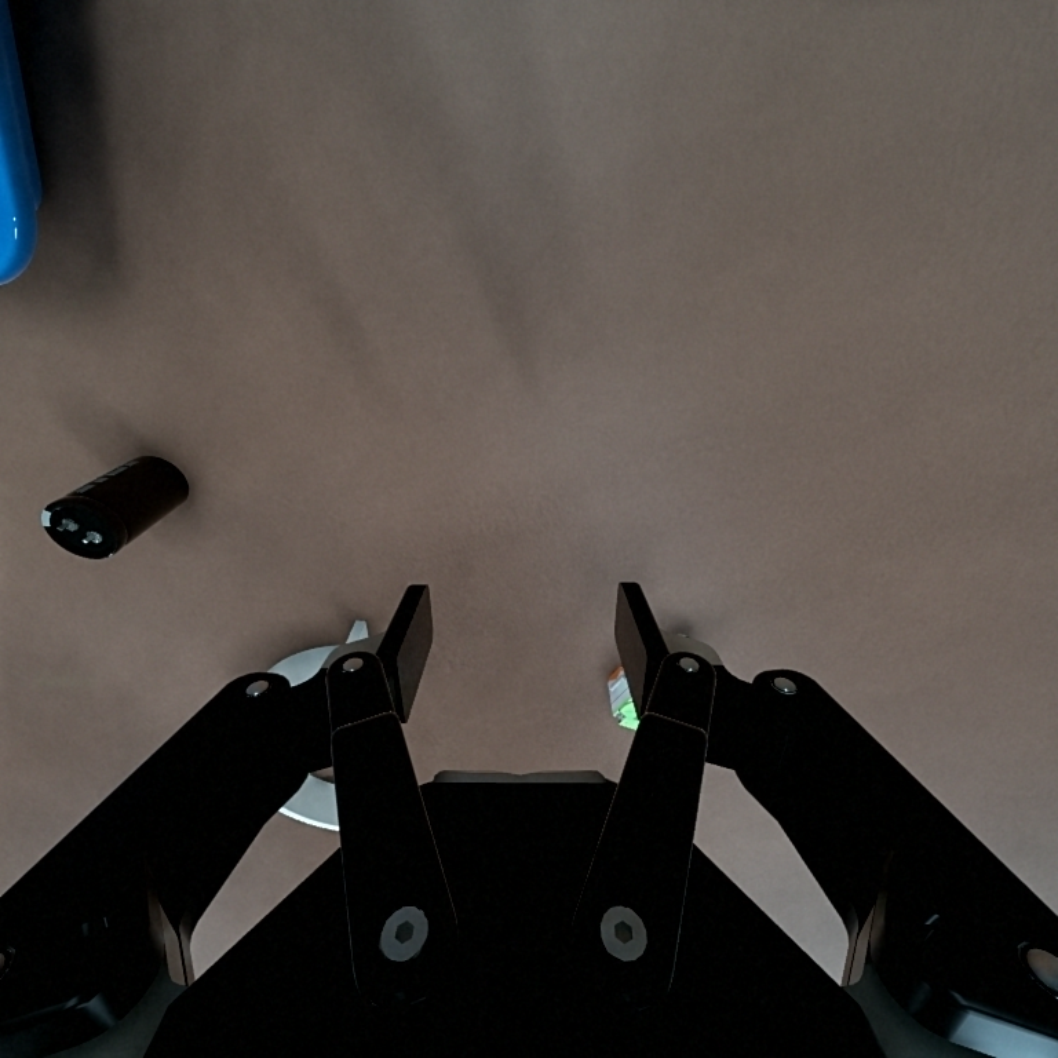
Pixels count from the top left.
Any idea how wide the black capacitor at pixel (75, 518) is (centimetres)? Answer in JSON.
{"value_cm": 3}
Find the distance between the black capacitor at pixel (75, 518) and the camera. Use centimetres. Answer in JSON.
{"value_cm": 18}
